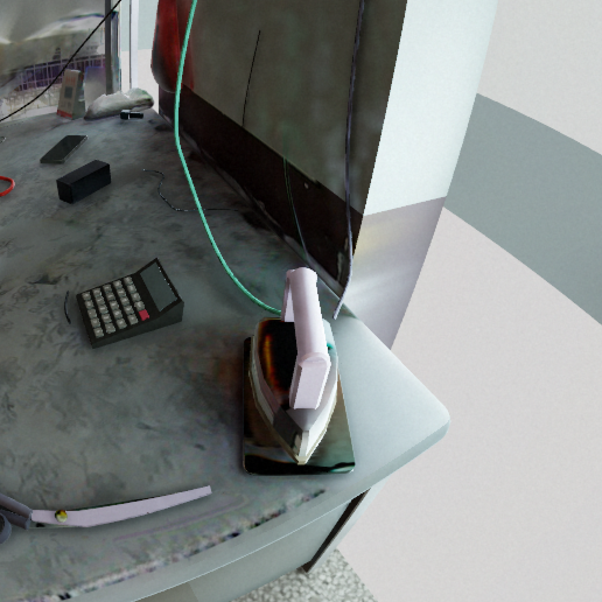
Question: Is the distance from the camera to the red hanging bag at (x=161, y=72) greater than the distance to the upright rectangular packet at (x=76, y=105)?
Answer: no

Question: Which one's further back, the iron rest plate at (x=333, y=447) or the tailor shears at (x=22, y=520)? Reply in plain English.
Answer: The iron rest plate lies farther out.

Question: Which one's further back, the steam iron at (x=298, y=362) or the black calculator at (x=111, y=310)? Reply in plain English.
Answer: Looks like the black calculator.

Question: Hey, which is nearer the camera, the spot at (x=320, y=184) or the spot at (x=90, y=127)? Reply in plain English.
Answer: That's the spot at (x=320, y=184).

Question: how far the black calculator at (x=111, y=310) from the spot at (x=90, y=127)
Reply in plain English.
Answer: The distance is about 0.857 metres.

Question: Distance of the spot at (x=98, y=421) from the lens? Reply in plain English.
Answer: 0.470 metres or so.

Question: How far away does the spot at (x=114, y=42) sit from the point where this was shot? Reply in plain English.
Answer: The depth is 1.235 metres.

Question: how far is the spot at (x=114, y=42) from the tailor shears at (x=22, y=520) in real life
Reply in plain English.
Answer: About 1.498 metres, straight-line.

